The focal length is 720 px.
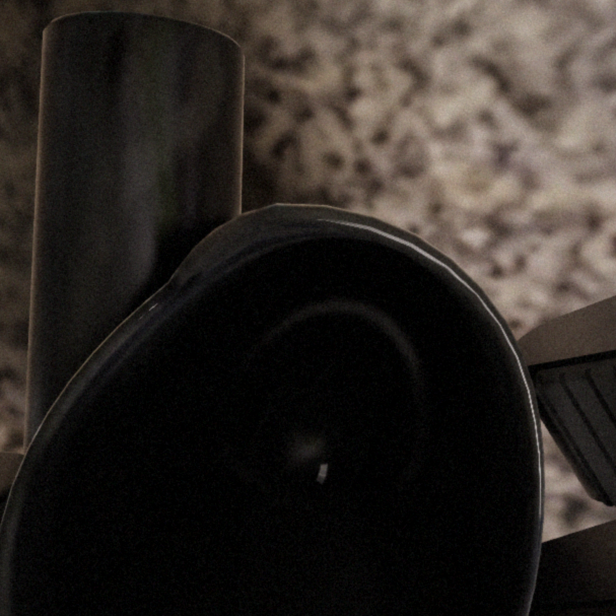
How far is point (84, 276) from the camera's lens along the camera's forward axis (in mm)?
112

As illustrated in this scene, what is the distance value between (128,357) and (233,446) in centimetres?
4.8

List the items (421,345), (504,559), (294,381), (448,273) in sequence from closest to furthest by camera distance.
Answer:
(448,273)
(504,559)
(294,381)
(421,345)

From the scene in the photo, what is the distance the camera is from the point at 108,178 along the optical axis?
0.11 m

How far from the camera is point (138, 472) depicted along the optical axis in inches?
5.09

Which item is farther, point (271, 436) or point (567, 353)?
point (271, 436)

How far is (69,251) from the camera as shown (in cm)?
11.3

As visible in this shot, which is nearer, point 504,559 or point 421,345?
point 504,559

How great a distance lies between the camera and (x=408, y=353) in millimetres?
145

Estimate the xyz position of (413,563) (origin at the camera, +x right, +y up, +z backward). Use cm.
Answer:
(1.7, -4.2, -11.7)

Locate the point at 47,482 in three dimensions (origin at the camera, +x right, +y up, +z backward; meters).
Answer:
(-0.035, -0.023, -0.096)

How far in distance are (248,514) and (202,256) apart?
6.8 cm

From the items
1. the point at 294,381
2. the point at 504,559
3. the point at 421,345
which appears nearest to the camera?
the point at 504,559

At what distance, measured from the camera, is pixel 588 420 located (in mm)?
88

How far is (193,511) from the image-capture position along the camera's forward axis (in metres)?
0.14

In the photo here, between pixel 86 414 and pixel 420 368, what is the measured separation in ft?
0.22

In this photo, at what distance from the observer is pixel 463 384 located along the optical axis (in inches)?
5.44

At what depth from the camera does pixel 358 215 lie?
2.89 inches

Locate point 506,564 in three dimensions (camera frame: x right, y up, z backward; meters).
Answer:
(0.027, -0.035, -0.097)

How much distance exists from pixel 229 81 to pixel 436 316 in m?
0.06

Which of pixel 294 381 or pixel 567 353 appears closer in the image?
pixel 567 353

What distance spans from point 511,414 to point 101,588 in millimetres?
62
